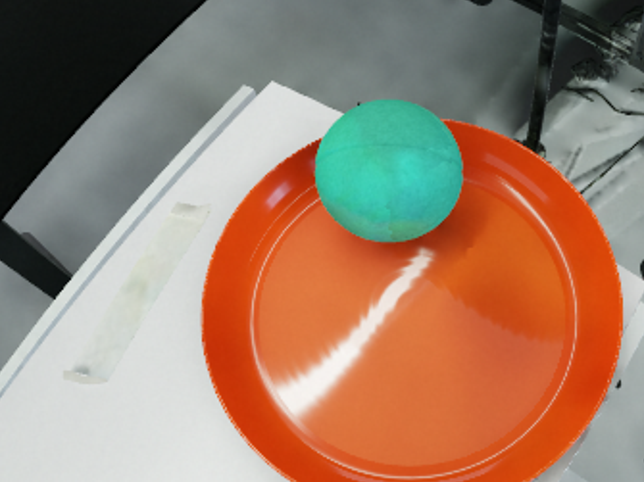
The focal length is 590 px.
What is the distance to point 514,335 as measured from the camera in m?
0.242

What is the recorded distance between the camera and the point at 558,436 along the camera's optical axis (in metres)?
0.209

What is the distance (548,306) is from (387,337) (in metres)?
0.074

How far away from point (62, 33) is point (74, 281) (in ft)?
1.565

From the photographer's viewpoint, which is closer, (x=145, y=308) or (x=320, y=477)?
(x=320, y=477)

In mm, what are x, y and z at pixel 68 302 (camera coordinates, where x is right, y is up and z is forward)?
(-136, -31, 293)

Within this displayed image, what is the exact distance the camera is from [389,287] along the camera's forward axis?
0.260m

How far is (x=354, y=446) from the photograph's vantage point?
0.233 metres

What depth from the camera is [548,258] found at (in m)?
0.256

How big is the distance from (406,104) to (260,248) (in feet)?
0.325

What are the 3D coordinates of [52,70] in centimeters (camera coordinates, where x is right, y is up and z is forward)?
(-30.6, 20.3, 60.7)

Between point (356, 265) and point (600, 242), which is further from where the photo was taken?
point (356, 265)

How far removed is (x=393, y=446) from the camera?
0.230m

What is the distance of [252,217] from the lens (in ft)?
0.923

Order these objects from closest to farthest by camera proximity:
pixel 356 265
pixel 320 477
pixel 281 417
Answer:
pixel 320 477
pixel 281 417
pixel 356 265

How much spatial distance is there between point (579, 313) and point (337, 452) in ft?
0.401

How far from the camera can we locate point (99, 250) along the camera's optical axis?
0.303 metres
